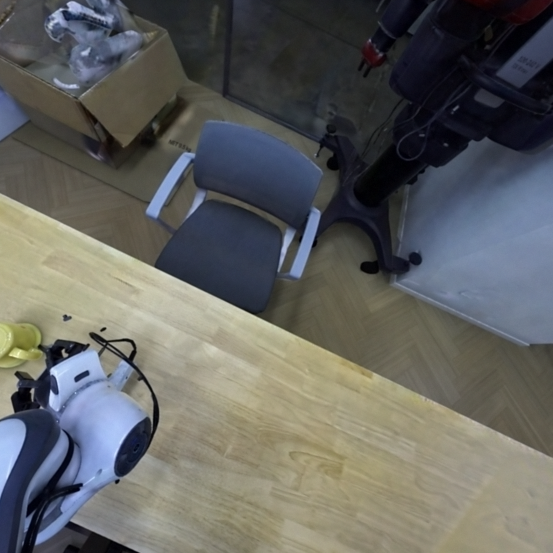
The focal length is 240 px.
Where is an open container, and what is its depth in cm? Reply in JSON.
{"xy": [44, 5], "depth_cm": 119.4}
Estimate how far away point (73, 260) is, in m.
0.68
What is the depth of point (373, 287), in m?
1.64
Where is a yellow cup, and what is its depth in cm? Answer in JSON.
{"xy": [16, 343], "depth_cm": 52.0}
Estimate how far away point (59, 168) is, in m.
1.50
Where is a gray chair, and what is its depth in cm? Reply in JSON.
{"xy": [206, 254], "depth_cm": 100.6}
